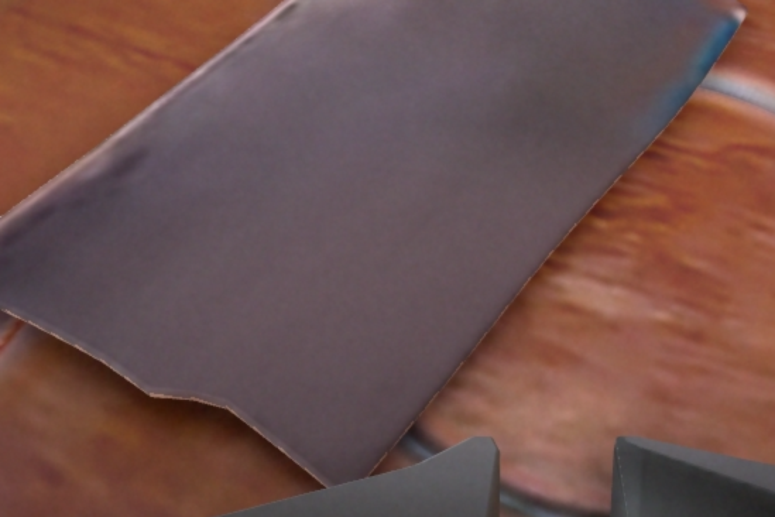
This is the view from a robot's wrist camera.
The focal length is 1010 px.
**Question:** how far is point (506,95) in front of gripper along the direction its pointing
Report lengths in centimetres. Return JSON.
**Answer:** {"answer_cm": 5.5}

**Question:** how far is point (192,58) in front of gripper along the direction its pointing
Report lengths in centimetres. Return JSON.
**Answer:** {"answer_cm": 6.9}

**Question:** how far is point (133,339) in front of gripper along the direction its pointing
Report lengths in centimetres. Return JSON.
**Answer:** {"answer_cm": 1.3}

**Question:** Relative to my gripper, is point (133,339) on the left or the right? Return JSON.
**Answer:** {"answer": "left"}

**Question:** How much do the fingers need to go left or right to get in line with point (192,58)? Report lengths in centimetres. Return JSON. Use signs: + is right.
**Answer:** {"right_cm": -5.5}

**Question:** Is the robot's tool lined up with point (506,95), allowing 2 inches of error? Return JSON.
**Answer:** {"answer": true}

